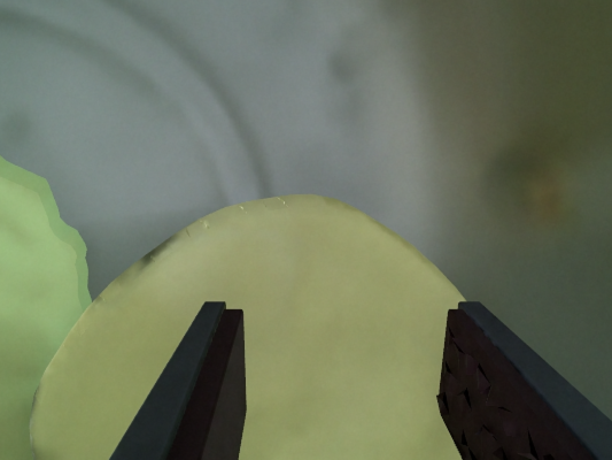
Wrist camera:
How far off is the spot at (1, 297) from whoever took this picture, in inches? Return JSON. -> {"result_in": 4.0}
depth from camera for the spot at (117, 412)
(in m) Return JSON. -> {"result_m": 0.106}
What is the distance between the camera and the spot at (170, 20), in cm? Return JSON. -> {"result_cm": 9.3}
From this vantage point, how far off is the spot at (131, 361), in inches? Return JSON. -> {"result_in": 4.1}
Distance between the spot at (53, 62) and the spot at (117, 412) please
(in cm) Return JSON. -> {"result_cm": 8.1}
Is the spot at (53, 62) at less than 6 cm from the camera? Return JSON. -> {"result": false}
